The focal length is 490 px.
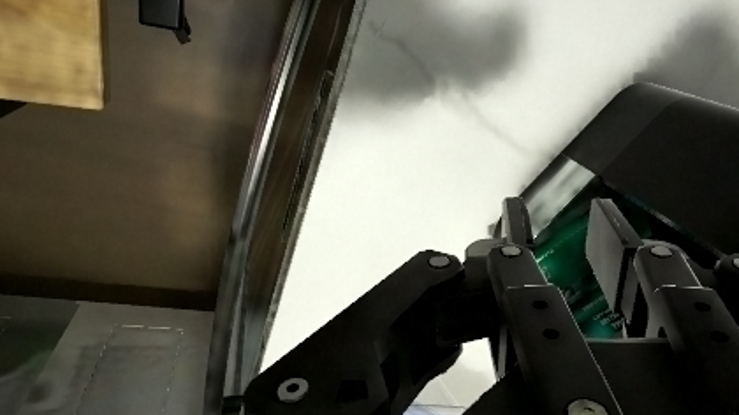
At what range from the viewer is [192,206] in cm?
125.1

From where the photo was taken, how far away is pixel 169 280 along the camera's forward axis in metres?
1.317

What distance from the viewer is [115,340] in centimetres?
108.3

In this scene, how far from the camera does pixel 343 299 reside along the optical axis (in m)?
0.329

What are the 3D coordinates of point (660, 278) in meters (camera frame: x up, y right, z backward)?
(-0.016, 0.066, -0.101)

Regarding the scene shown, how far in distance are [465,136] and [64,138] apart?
1.082 metres

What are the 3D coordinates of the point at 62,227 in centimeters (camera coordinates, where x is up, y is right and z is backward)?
(-4.5, -63.2, -122.9)

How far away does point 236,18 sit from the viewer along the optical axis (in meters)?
1.101

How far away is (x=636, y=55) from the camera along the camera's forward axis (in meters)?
0.291

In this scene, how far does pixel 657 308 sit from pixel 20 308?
4.095 feet

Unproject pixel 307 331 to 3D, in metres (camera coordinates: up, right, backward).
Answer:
(-0.081, -0.035, -0.335)

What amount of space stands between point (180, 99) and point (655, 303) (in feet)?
3.841

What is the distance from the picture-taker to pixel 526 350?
8.0 cm

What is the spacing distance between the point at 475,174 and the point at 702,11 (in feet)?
0.606

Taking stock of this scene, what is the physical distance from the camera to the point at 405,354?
0.349 feet

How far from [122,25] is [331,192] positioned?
96.2 cm

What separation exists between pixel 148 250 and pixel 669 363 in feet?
4.314

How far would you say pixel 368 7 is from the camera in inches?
10.25
